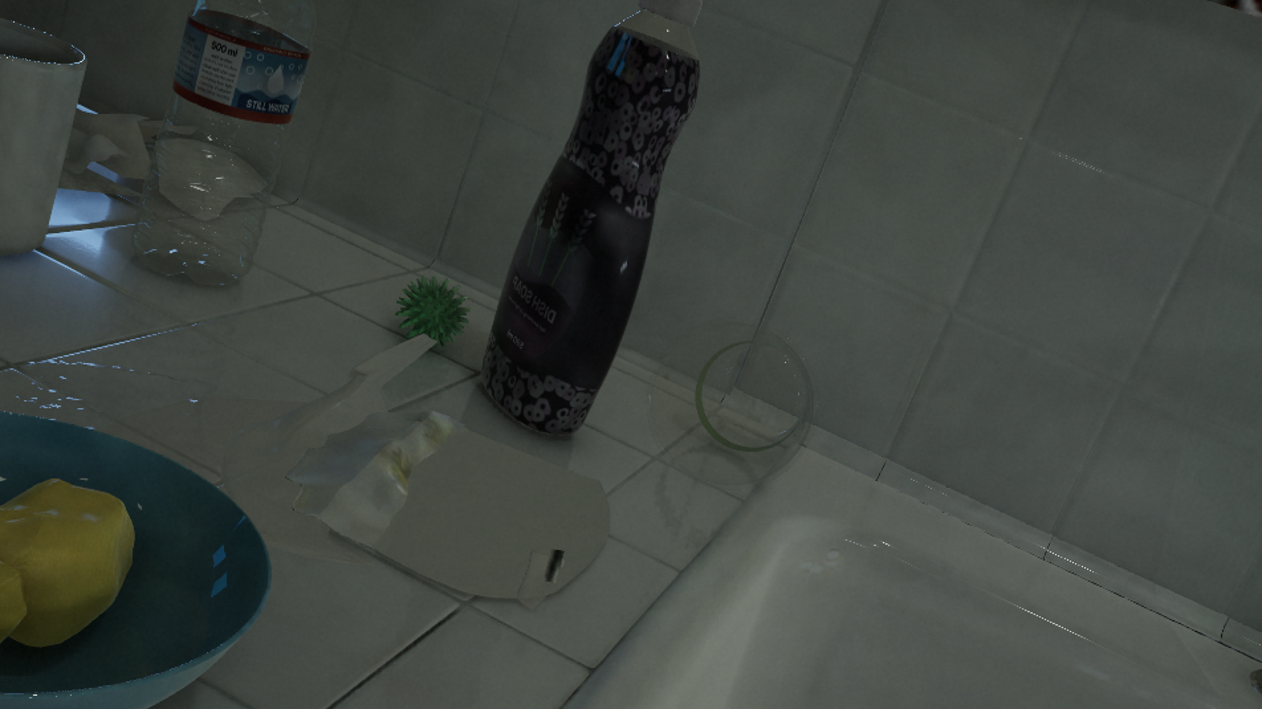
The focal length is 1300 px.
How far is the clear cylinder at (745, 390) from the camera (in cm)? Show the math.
Physical span ~ 9.3 cm
Edges: (672, 464), (794, 342)
Span in the image = sqrt((794 - 672)**2 + (464 - 342)**2) = 173 px
Depth = focal length * physical span / span in the image = 1300 * 9.3 / 173 = 69.9 cm
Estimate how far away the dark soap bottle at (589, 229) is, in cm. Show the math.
Physical span ~ 21.9 cm
Edges: (525, 425), (661, 15)
Span in the image = sqrt((661 - 525)**2 + (425 - 15)**2) = 432 px
Depth = focal length * physical span / span in the image = 1300 * 21.9 / 432 = 65.9 cm
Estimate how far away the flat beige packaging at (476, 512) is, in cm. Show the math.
Physical span ~ 12.8 cm
Edges: (320, 446), (591, 562)
Span in the image = sqrt((591 - 320)**2 + (562 - 446)**2) = 295 px
Depth = focal length * physical span / span in the image = 1300 * 12.8 / 295 = 56.4 cm
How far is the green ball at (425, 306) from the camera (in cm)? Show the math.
Physical span ~ 3.5 cm
Edges: (397, 300), (459, 315)
Span in the image = sqrt((459 - 397)**2 + (315 - 300)**2) = 64 px
Depth = focal length * physical span / span in the image = 1300 * 3.5 / 64 = 71.1 cm
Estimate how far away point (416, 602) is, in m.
0.489
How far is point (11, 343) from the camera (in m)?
0.562
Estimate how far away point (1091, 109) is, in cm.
74.6
